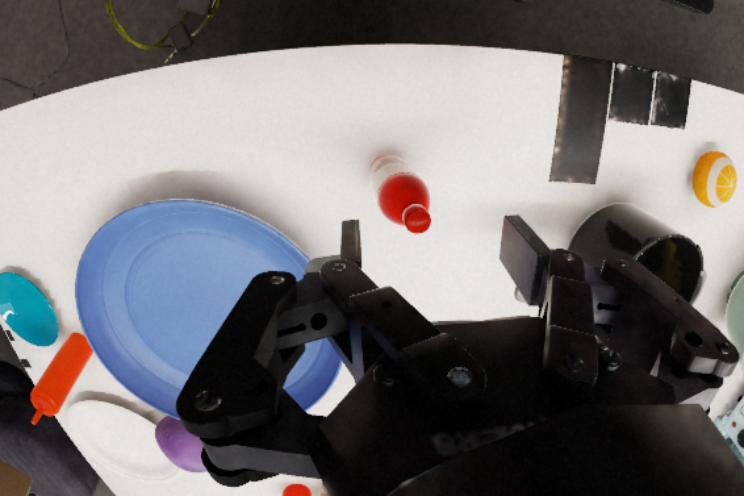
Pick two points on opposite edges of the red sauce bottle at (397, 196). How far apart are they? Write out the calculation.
Physical span ≈ 3.1 cm
Edge pixels: (381, 213), (418, 176)
Span in the image = √((418 - 381)² + (213 - 176)²) = 52 px
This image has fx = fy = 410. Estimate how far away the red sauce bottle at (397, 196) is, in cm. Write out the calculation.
Distance from the camera = focal length × physical span / span in the image = 410 × 3.1 / 52 = 24.4 cm
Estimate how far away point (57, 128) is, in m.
0.262
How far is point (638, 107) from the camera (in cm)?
28.7
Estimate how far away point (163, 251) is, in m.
0.317
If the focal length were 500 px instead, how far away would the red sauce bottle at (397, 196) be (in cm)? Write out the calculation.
Distance from the camera = focal length × physical span / span in the image = 500 × 3.1 / 52 = 29.8 cm
